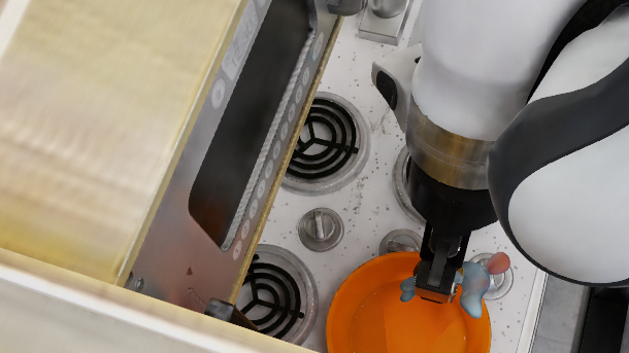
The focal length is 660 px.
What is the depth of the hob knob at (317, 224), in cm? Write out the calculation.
Actual size ≈ 3.7 cm
Edges: (308, 215), (330, 237)
Apparent size = sqrt((330 - 308)^2 + (237 - 215)^2) = 31 px
Distance = focal length * actual size / apparent size = 660 * 3.7 / 31 = 78.8 cm
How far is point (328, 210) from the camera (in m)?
0.756
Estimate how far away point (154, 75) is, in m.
0.344
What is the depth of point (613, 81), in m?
0.244
